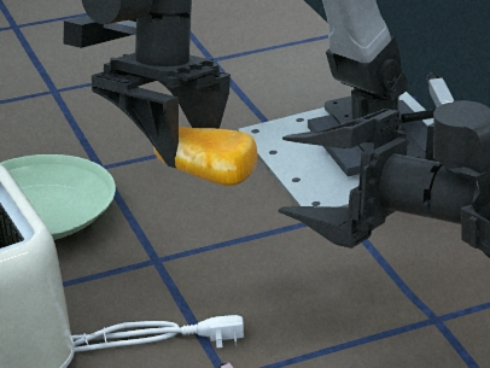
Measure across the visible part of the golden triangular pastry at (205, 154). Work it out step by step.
Physical size: about 8.3 cm
Edges: (177, 151), (256, 161)
Size in the image = sqrt((256 - 177)^2 + (161 - 151)^2) = 80 px
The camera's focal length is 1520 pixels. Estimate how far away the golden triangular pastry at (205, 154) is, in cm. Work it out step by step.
Depth = focal length * physical size / size in the image = 1520 * 8.3 / 80 = 157.7 cm
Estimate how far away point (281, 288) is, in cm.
173.5
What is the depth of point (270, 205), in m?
1.894
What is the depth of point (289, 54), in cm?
227.0
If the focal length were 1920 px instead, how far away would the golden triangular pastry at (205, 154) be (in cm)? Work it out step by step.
Depth = focal length * physical size / size in the image = 1920 * 8.3 / 80 = 199.2 cm
